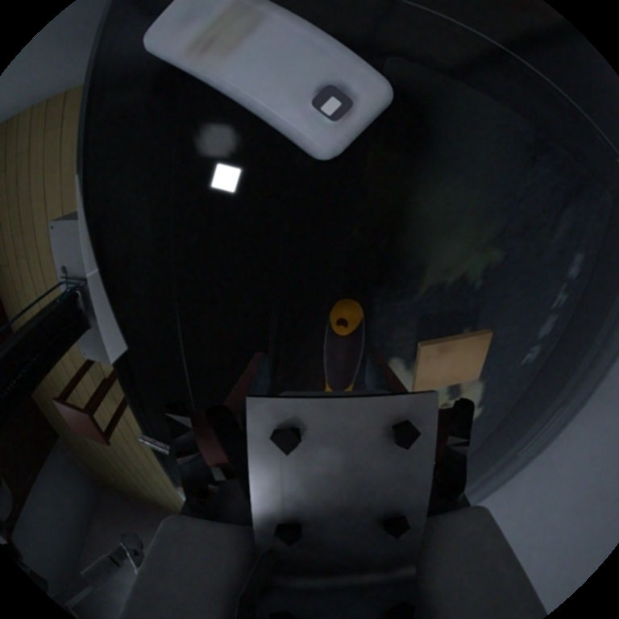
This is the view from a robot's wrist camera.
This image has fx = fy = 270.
I need to line up with the spot at (419, 363). How far sideways? Give it in meters.
Right: 0.095 m.
which way to nudge the arm for the small light wooden block @ (459, 356), left or right
Right.
How much more must the gripper move forward for its fingers to be level with the spot at (460, 369)? Give it in meters.
0.060 m.
Where do I need to move, side to side and up and down, to be pointing at the spot at (460, 369)? Give it in meters.
Right: 0.146 m, then down: 0.042 m.
